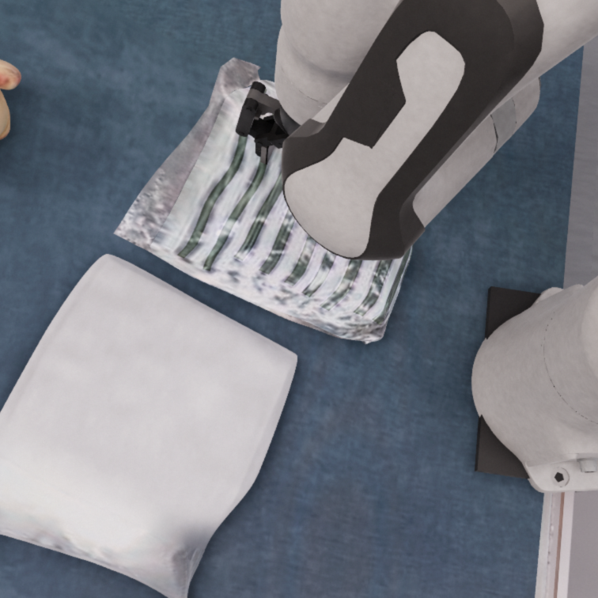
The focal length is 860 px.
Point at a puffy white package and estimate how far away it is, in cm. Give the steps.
Pixel: (154, 385)
Opposite edges: (68, 554), (205, 304)
Size in the image = sqrt((205 - 68)^2 + (554 - 304)^2) = 285 px
Actual size: about 23.8 cm
Depth = focal length * actual size / size in the image = 860 * 23.8 / 285 = 71.8 cm
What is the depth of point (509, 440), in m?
0.75
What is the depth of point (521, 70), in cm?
35.1
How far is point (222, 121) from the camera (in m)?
0.83
